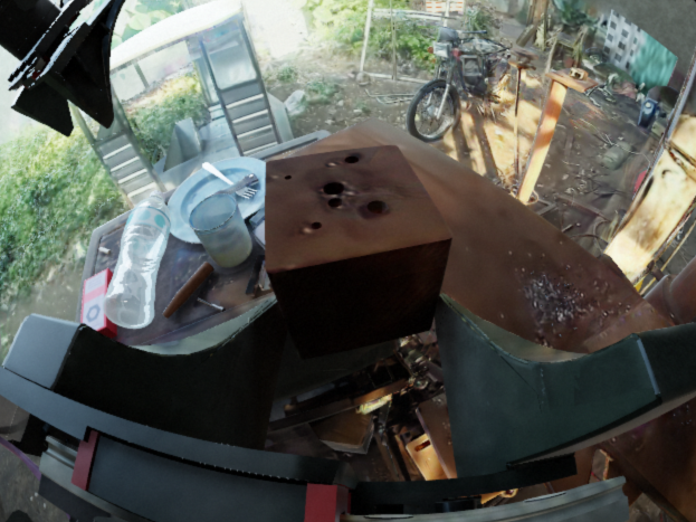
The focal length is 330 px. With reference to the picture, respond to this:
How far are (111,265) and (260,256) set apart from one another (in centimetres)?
30.7

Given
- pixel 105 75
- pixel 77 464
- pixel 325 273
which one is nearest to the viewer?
pixel 77 464

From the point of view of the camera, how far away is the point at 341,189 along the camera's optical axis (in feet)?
0.444

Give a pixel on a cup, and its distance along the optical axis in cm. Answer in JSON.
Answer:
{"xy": [210, 219], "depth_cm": 44.9}

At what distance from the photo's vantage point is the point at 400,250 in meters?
0.108

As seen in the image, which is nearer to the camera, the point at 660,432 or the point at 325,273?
the point at 325,273

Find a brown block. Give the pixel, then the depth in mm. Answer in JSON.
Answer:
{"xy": [371, 282], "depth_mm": 116}

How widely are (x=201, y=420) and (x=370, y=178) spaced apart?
0.110m

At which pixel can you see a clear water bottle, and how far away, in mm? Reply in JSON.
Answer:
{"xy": [146, 221], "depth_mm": 433}

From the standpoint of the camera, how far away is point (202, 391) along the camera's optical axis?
71 millimetres

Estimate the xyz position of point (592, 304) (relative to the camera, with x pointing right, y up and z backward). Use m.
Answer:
(0.190, -0.034, -0.203)

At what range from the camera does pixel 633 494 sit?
126 millimetres

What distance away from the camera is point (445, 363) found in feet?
0.410

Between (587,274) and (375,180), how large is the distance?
0.209 meters

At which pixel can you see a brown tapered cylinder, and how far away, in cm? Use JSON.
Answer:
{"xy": [197, 278], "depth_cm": 42.6}

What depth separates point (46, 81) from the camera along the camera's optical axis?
0.458 feet

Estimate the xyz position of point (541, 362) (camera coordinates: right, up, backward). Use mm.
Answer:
(38, -20, -55)

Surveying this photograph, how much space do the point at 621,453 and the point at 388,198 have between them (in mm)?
225

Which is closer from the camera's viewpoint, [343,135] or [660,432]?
[660,432]

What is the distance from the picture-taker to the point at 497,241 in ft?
0.806

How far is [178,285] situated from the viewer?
0.442 m
